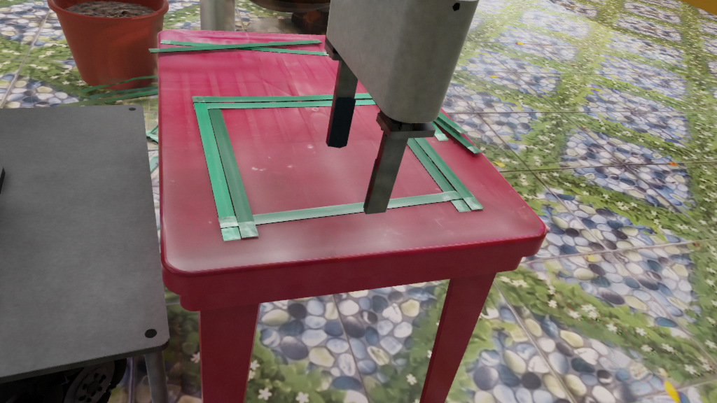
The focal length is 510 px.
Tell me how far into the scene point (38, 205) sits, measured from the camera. It's about 70.2 centimeters away.
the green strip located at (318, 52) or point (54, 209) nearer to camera The closer one is point (54, 209).
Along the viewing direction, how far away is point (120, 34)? Estimated at 145.1 centimeters.
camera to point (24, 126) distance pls That's 84.8 centimeters.
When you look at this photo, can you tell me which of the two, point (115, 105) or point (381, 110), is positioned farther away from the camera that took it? Point (115, 105) is further away.
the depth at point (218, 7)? Looks like 155.2 centimeters.
